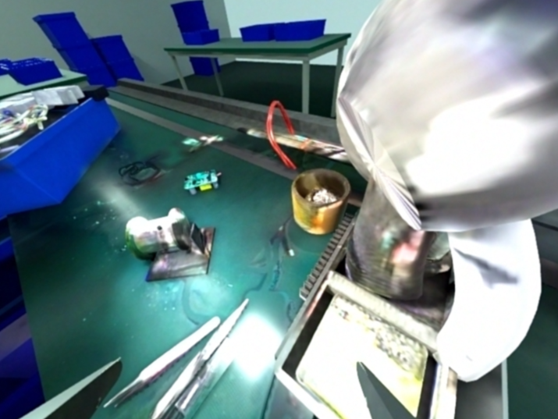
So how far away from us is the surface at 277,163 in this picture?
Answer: about 16.6 inches
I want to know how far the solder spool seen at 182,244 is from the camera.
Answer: about 9.8 inches
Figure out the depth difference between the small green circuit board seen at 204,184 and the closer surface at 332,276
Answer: about 8.9 inches
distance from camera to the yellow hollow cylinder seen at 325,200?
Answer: about 10.8 inches
